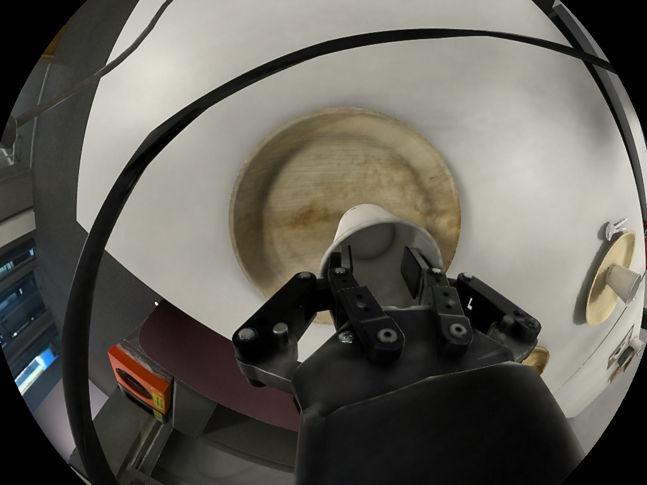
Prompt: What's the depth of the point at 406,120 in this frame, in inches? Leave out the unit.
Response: 8.4

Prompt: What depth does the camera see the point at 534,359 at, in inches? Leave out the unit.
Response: 12.9

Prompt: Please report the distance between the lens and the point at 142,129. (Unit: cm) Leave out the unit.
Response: 23.0

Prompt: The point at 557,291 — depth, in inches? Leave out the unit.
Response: 10.6

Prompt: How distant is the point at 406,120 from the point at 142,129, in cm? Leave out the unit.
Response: 34.2

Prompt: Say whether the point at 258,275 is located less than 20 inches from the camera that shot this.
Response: Yes.

